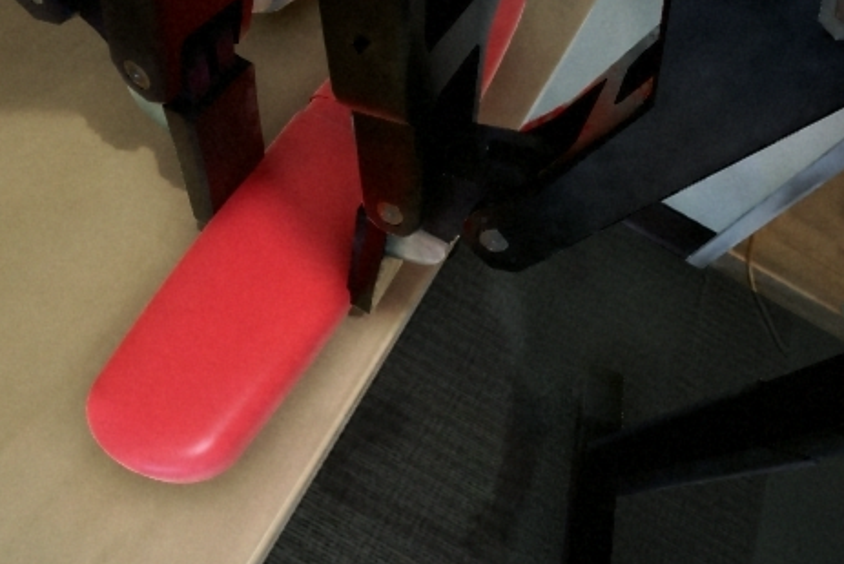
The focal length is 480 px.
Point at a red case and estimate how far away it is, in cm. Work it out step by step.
Location: (219, 327)
Edges: (187, 251), (320, 350)
Size in pixels = sqrt((320 - 187)^2 + (350 - 251)^2) = 166 px
Physical size: about 3.9 cm
Distance from the camera = focal length * physical size / size in pixels = 480 * 3.9 / 166 = 11.3 cm
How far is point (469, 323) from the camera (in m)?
1.028
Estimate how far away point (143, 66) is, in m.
0.083
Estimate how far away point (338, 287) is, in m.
0.116
